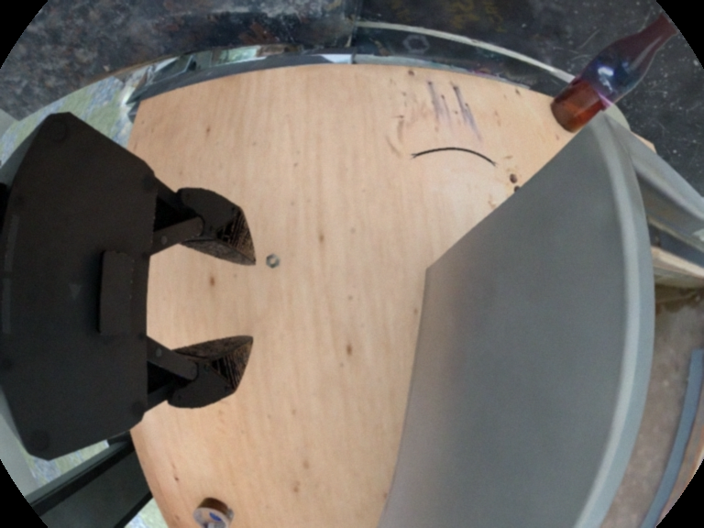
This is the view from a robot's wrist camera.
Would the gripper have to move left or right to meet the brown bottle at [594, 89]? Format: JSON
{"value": "right"}
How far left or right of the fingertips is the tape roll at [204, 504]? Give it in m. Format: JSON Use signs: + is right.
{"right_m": -0.083}
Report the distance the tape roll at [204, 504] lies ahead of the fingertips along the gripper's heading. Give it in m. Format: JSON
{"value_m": 0.014}
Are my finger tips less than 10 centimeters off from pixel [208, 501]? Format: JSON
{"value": false}
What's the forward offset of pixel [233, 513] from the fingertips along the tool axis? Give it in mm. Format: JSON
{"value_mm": 31}
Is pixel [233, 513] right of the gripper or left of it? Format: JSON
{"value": "left"}
